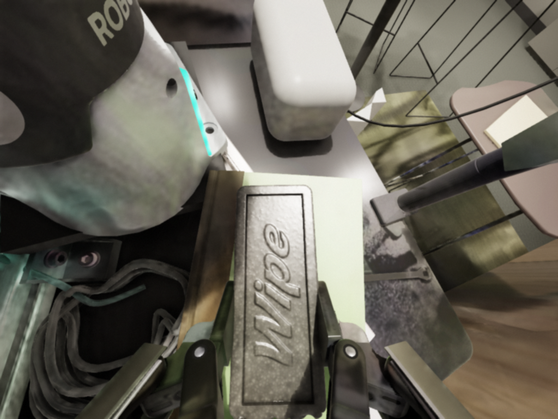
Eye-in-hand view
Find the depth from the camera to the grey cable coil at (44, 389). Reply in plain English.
It's roughly 5.9 inches from the lens.
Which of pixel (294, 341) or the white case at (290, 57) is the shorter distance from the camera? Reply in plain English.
The nearer one is pixel (294, 341).
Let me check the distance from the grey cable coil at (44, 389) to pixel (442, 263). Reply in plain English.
About 65.2 inches apart.
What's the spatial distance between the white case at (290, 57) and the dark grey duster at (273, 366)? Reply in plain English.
It comes to 10.6 inches.
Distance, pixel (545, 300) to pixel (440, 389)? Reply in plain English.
They're about 51.3 inches apart.
